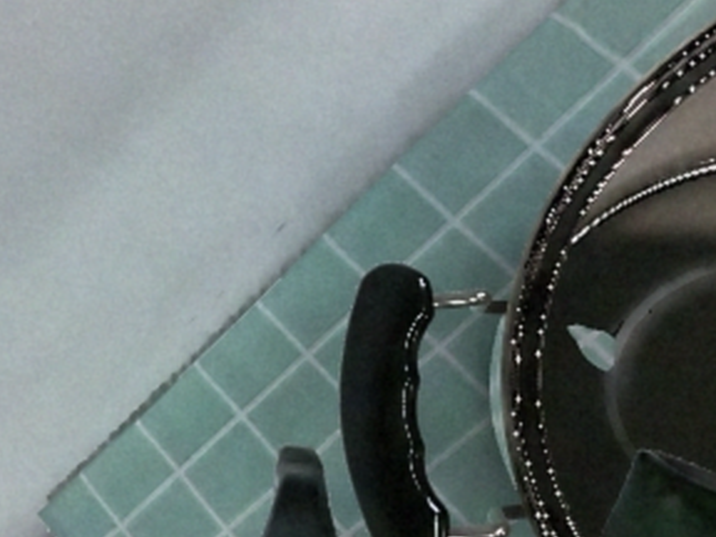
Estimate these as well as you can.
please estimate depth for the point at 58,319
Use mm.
roughly 186 millimetres
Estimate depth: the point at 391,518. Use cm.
roughly 16 centimetres
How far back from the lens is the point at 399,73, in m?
roughly 0.26 metres
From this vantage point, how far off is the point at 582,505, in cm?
roughly 30 centimetres
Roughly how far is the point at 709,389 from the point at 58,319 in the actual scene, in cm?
roughly 27 centimetres
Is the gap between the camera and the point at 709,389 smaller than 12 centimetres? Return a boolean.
false
